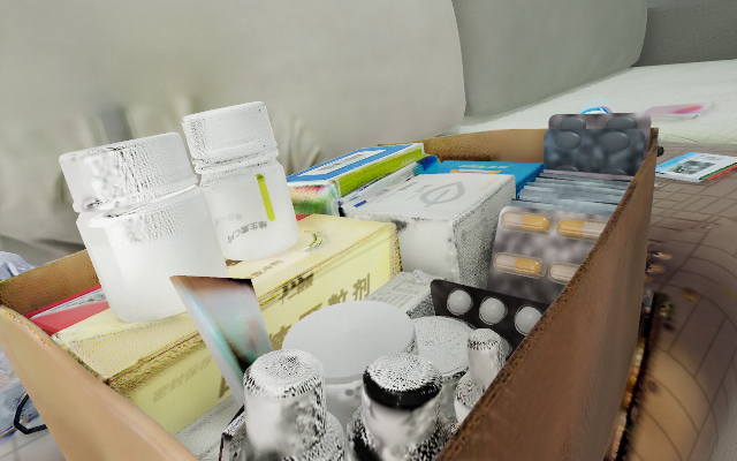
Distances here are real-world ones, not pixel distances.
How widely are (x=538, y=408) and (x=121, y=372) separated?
10.7 cm

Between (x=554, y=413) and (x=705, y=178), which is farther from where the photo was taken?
(x=705, y=178)

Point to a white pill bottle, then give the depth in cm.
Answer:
(135, 252), 13.8 cm

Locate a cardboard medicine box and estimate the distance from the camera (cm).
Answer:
(556, 394), 10.5 cm

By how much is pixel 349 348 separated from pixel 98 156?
0.313 ft

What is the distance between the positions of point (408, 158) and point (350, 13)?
39.4cm

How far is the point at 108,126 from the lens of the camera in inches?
16.35

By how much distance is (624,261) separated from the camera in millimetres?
156

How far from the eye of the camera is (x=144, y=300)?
0.469ft

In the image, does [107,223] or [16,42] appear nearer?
[107,223]

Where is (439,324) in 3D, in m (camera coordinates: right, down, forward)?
(0.026, 0.035, 0.162)

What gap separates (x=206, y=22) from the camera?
47.1 cm

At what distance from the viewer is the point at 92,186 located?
13.4 centimetres

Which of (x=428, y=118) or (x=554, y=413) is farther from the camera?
(x=428, y=118)

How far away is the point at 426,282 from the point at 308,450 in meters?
0.130

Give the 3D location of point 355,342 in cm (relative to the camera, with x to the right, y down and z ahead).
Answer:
(-0.3, 2.6, 10.3)

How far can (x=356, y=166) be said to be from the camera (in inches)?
10.25

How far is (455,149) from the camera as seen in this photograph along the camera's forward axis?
0.312 m

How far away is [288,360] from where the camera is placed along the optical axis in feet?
0.254

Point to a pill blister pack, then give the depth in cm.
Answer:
(595, 149), 24.8 cm
